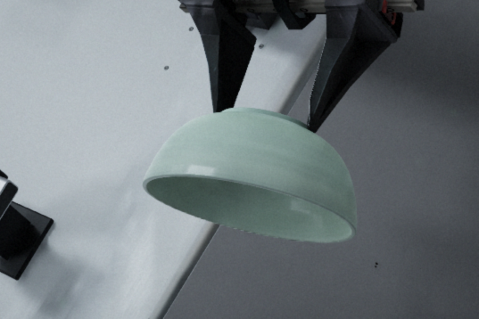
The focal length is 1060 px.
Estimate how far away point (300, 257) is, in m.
0.864
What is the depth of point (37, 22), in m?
1.187
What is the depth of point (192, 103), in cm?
101.2
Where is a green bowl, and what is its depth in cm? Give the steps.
Location: (245, 146)
Edges: (161, 147), (355, 195)
Apparent size = √((355 − 161)² + (195 − 147)²) = 200 px
Actual size ≈ 11.8 cm
Depth = focal length × actual size / apparent size = 1060 × 11.8 / 200 = 62.5 cm
